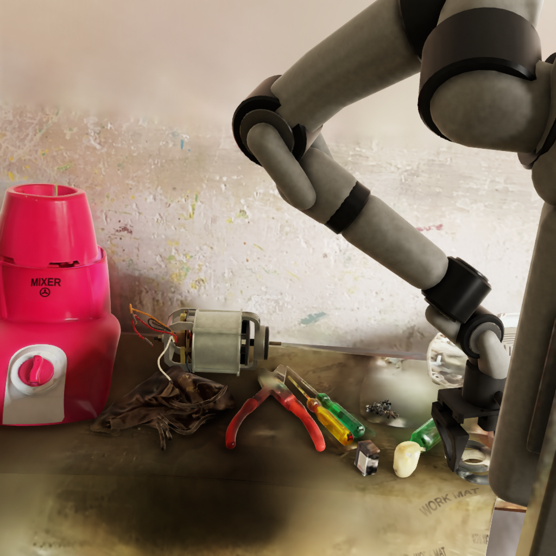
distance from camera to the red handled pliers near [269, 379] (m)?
Approximately 1.114 meters.
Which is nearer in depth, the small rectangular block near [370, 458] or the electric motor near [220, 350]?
The small rectangular block.
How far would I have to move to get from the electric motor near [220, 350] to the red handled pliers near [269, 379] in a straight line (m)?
Approximately 0.090 meters.
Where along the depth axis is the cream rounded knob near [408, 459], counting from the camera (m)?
Approximately 0.919 meters.
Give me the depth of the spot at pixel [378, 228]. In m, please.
Approximately 0.793 meters.
